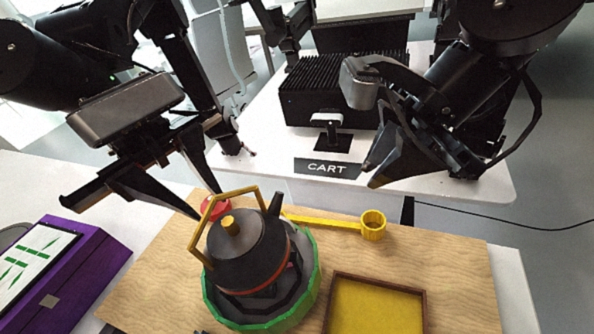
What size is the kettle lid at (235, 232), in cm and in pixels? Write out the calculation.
Real size ≈ 6.1 cm
Edge pixels: (213, 255), (256, 212)
Size in the image = √((256 - 213)² + (255 - 212)²) = 61 px
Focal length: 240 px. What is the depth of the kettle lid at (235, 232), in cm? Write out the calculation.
Depth = focal length · real size / size in the image = 240 · 6.1 / 61 = 24.0 cm
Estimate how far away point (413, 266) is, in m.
0.35
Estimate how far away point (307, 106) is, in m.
0.71
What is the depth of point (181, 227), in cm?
48.5
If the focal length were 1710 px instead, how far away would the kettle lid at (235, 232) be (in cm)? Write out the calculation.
Depth = focal length · real size / size in the image = 1710 · 6.1 / 61 = 171.0 cm
